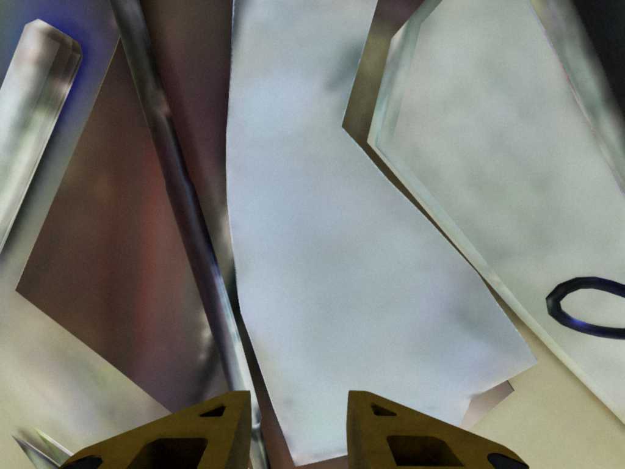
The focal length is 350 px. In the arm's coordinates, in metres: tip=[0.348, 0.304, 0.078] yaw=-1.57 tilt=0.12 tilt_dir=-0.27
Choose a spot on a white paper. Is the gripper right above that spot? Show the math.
White paper: at (354, 308)
Going straight down, the gripper lands at: (297, 333)
Gap right in the image ≈ 0.018 m
Gap up in the image ≈ 0.011 m
Image right, in the arm's axes = (cos(yaw), sin(yaw)) = (cos(-1.57), sin(-1.57)) = (0.001, -1.000)
Image up, in the arm's axes = (-sin(yaw), cos(yaw)) = (1.000, 0.001)
Move = gap right · image right + gap up · image up = 0.018 · (0.001, -1.000) + 0.011 · (1.000, 0.001) = (0.011, -0.018) m
Target = tip + move = (0.348, 0.304) + (0.011, -0.018) = (0.359, 0.286) m
Length of the move = √(0.011² + (-0.018)²) = 0.021 m
Lined up (within 0.02 m)? 0.021 ≥ 0.02, so no
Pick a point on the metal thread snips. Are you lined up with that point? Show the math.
Metal thread snips: at (35, 454)
Going straight down, the gripper lands at: (297, 333)
Gap right in the image ≈ -0.104 m
Gap up in the image ≈ -0.058 m
Image right, in the arm's axes = (cos(yaw), sin(yaw)) = (cos(-1.57), sin(-1.57)) = (0.001, -1.000)
Image up, in the arm's axes = (-sin(yaw), cos(yaw)) = (1.000, 0.001)
Move = gap right · image right + gap up · image up = -0.104 · (0.001, -1.000) + (-0.058) · (1.000, 0.001) = (-0.058, 0.104) m
Target = tip + move = (0.348, 0.304) + (-0.058, 0.104) = (0.290, 0.408) m
Length of the move = √((-0.058)² + 0.104²) = 0.119 m
Lined up (within 0.02 m)? 0.119 ≥ 0.02, so no
